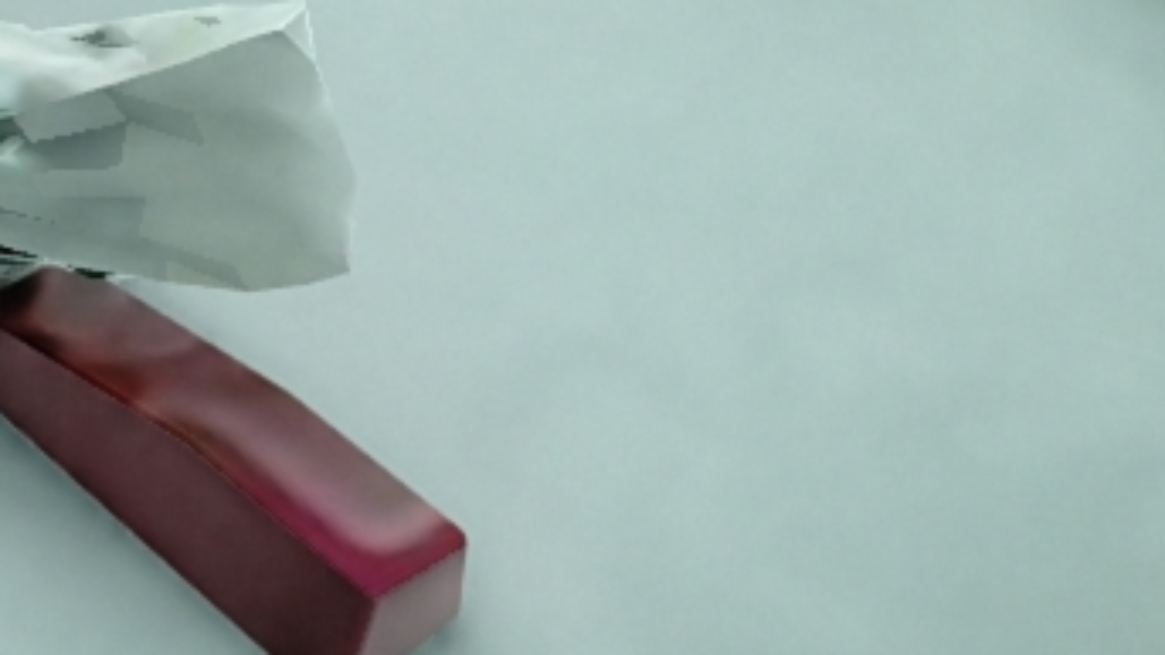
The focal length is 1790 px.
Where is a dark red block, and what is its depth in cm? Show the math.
Pixel: (290, 480)
Opposite edges: (139, 539), (278, 384)
Span in the image = sqrt((278 - 139)^2 + (539 - 384)^2) = 208 px
Actual span: about 5.8 cm
Distance from the camera = focal length * actual span / span in the image = 1790 * 5.8 / 208 = 49.9 cm
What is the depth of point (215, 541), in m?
0.470
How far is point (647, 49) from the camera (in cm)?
63.5
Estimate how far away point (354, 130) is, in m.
0.599
